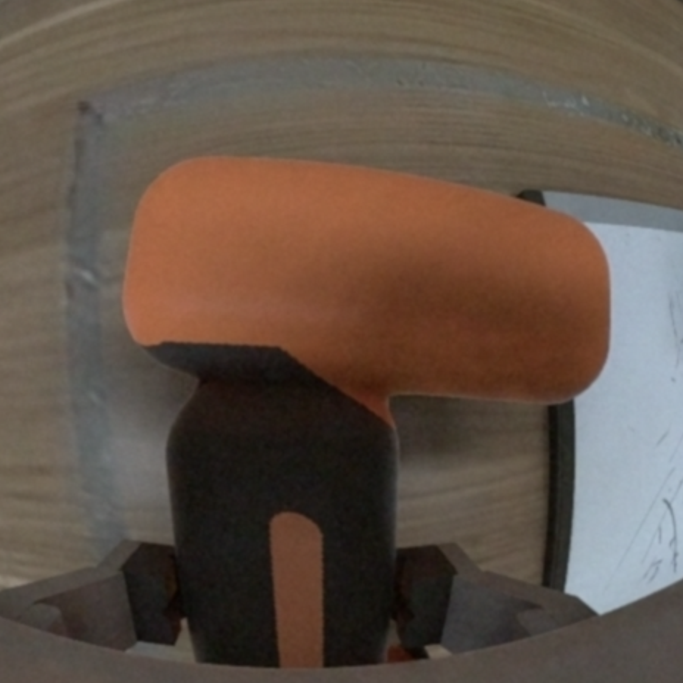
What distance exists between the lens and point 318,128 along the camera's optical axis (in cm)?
16.1

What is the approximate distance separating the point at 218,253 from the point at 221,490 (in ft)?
0.123

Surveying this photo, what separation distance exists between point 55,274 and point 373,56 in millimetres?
186

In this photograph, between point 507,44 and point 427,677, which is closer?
point 427,677

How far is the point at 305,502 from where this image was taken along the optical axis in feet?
0.190

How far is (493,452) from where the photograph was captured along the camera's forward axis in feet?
0.534

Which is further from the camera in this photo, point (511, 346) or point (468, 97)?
point (468, 97)

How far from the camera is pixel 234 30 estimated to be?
0.159m

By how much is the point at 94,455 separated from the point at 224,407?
0.123 meters

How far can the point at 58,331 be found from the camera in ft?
0.466

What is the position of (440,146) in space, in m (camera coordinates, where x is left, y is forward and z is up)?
(-0.048, 0.168, 0.092)

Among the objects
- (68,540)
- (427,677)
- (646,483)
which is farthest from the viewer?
(646,483)

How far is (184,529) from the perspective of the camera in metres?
0.058

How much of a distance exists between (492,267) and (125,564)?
8.7cm

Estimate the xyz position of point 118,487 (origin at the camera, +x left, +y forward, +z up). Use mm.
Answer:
(95, 142, -62)

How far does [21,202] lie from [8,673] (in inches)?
8.05

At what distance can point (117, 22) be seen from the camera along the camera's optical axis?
0.152 metres

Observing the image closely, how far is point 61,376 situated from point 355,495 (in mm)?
149

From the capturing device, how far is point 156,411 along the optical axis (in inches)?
5.75

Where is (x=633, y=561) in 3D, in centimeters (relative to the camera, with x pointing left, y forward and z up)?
(-17.5, 16.1, -12.1)

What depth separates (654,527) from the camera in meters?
0.164

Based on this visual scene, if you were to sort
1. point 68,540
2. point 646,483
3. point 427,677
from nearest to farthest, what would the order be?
point 427,677
point 68,540
point 646,483

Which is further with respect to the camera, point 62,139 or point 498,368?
point 62,139
